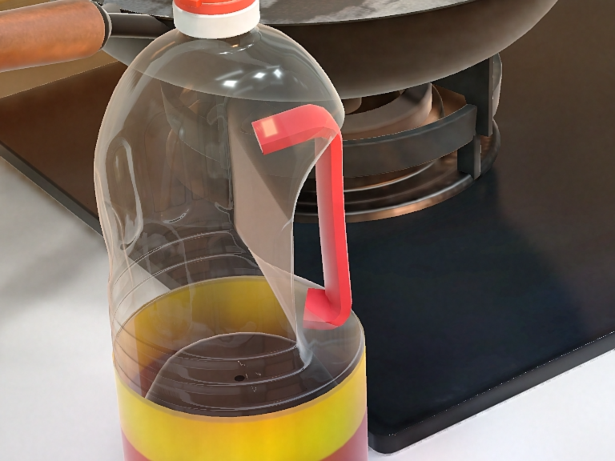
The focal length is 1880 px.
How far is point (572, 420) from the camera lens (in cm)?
90.2

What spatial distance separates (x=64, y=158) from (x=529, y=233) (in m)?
0.288

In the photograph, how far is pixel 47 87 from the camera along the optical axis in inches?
47.75

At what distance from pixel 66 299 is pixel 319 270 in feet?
0.449

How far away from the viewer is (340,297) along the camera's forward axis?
0.783 m

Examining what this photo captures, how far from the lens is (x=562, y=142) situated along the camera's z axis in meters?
1.122

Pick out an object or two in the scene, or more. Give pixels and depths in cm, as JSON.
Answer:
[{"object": "pan support", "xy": [484, 94], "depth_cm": 105.3}, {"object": "clear bottle", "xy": [172, 158], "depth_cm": 70.3}]

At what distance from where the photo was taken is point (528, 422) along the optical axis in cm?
90.2

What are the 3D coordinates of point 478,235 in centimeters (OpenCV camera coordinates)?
(9.4, 0.3, 103.2)

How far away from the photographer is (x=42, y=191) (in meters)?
1.118

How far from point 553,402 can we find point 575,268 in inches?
4.24

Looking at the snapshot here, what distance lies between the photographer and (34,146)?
1.143 m

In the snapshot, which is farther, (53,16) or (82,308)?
(82,308)

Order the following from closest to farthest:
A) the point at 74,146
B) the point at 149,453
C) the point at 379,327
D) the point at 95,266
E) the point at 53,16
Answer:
1. the point at 149,453
2. the point at 53,16
3. the point at 379,327
4. the point at 95,266
5. the point at 74,146

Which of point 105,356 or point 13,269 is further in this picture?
point 13,269

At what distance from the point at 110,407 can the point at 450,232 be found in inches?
8.84

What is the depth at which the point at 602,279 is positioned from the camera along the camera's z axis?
98.9cm

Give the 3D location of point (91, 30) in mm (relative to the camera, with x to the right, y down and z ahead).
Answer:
(-103, -95, 896)
